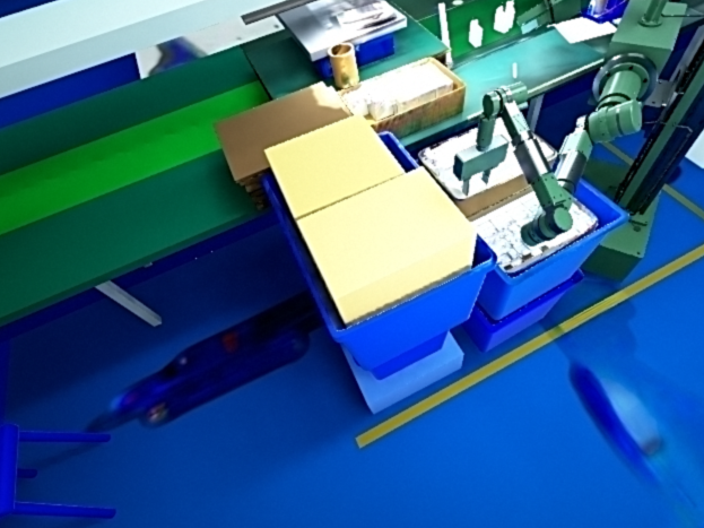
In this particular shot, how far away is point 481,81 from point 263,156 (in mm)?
886

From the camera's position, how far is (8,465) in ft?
4.10

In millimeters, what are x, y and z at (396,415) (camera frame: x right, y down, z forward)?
(186, 623, 1493)

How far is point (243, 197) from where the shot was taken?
4.260 ft

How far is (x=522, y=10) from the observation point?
5.488 feet

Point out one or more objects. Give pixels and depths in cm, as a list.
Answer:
- open brown box [411, 122]: 129.1 cm
- blue tote [504, 294]: 108.8 cm
- pale yellow box [316, 170]: 98.0 cm

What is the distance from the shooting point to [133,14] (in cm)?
115.7

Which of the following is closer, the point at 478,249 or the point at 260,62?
the point at 478,249

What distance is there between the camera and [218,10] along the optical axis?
1.17 metres

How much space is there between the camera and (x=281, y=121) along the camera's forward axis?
4.136ft

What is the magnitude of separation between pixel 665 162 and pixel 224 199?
158.5 centimetres

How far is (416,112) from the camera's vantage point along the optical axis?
1265 mm

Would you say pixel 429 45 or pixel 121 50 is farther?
pixel 429 45

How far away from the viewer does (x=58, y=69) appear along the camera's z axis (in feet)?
3.73

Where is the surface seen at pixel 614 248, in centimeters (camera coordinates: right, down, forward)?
(108.6, -6.4, 146.0)

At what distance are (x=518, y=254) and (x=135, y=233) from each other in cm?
121.8

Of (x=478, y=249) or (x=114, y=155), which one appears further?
(x=114, y=155)

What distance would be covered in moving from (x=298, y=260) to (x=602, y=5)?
65.01 inches
